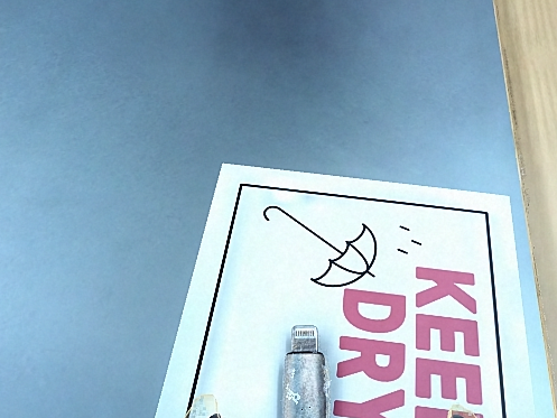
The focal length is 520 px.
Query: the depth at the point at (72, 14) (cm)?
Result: Roughly 21.2 centimetres from the viewpoint.
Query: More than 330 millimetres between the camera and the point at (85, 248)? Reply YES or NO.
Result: NO
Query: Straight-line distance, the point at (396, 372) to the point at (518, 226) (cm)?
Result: I get 6.1 centimetres.
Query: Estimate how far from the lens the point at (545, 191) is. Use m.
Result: Roughly 0.184 metres.
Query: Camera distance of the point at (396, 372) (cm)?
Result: 12.6 centimetres from the camera.
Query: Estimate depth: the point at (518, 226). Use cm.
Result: The camera is 15.1 centimetres from the point at (518, 226).
